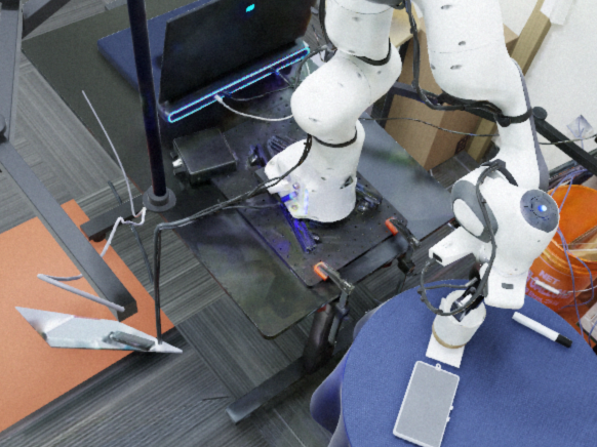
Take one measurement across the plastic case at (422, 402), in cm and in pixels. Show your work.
Physical size: about 9.7 cm
Endpoints: (404, 396), (450, 412)
Size in pixels = sqrt((450 - 404)^2 + (412 - 396)^2) = 49 px
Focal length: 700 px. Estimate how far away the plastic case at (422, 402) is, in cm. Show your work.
Depth = focal length * physical size / size in pixels = 700 * 9.7 / 49 = 138.6 cm
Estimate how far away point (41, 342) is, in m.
2.137
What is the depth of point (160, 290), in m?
2.291
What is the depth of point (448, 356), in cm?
149.0
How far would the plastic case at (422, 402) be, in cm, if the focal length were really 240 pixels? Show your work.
Depth = focal length * physical size / size in pixels = 240 * 9.7 / 49 = 47.5 cm
